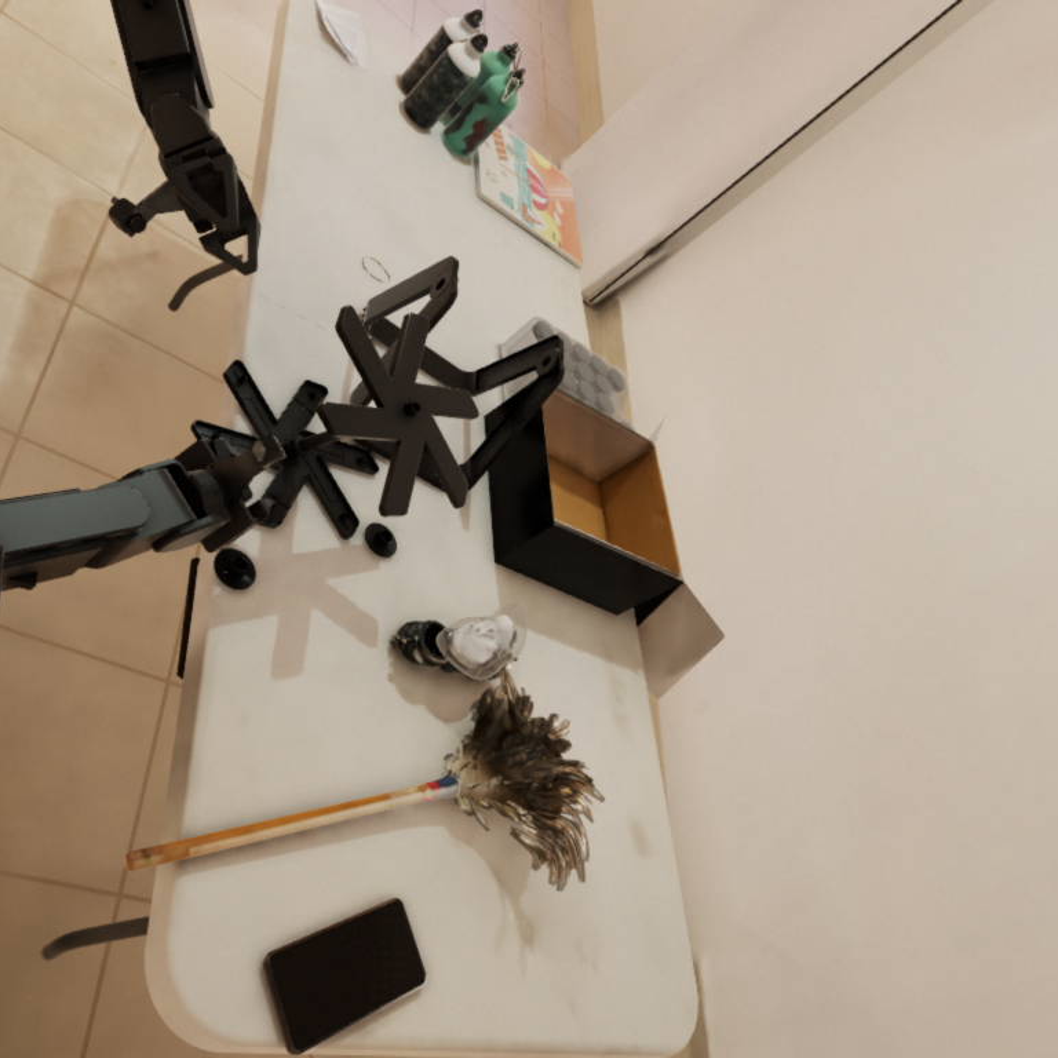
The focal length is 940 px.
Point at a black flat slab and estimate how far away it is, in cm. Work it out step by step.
Position in the image: (329, 995)
Edges: (323, 927), (363, 1019)
Apparent size = √((363 - 323)² + (1019 - 927)²) = 100 px
True size ≈ 9.2 cm
Distance from the camera = focal length × true size / apparent size = 940 × 9.2 / 100 = 86.5 cm
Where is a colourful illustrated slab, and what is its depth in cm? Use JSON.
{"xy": [532, 193], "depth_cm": 201.8}
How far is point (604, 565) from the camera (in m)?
1.39
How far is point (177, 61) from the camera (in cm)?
104.0
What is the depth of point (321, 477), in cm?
120.5
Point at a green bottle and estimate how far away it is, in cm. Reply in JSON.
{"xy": [458, 134], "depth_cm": 186.6}
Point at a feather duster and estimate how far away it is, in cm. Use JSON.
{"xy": [542, 785], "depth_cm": 109.7}
